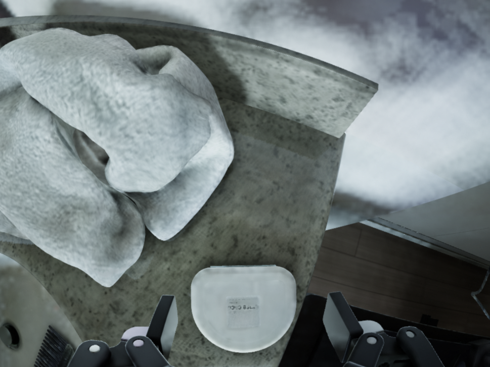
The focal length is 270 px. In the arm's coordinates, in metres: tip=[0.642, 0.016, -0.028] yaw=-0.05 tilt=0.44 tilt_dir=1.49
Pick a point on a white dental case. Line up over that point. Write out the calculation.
White dental case: at (233, 318)
Going straight down, the gripper lands at: (245, 289)
Offset right in the picture ≈ -0.009 m
Offset up in the picture ≈ -0.022 m
Picture right, in the arm's axes = (cos(yaw), sin(yaw)) = (cos(-0.05), sin(-0.05)) = (0.999, -0.050)
Picture up, in the arm's axes = (-sin(yaw), cos(yaw)) = (0.050, 0.999)
Move = offset right · picture right + offset up · picture up = -0.009 · (0.999, -0.050) + (-0.022) · (0.050, 0.999) = (-0.010, -0.022) m
Goal = tip + move = (0.642, 0.016) + (-0.010, -0.022) = (0.632, -0.006) m
Length of the move = √((-0.010)² + (-0.022)²) = 0.024 m
Lined up already (within 0.02 m)? 0.024 ≥ 0.02, so no
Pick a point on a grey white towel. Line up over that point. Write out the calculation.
Grey white towel: at (59, 121)
Going straight down, the gripper lands at: (245, 289)
Offset right in the picture ≈ -0.135 m
Offset up in the picture ≈ 0.114 m
Picture right, in the arm's axes = (cos(yaw), sin(yaw)) = (cos(-0.05), sin(-0.05)) = (0.999, -0.050)
Picture up, in the arm's axes = (-sin(yaw), cos(yaw)) = (0.050, 0.999)
Move = offset right · picture right + offset up · picture up = -0.135 · (0.999, -0.050) + 0.114 · (0.050, 0.999) = (-0.129, 0.121) m
Goal = tip + move = (0.642, 0.016) + (-0.129, 0.121) = (0.513, 0.137) m
Length of the move = √((-0.129)² + 0.121²) = 0.177 m
Lined up already (within 0.02 m)? 0.177 ≥ 0.02, so no
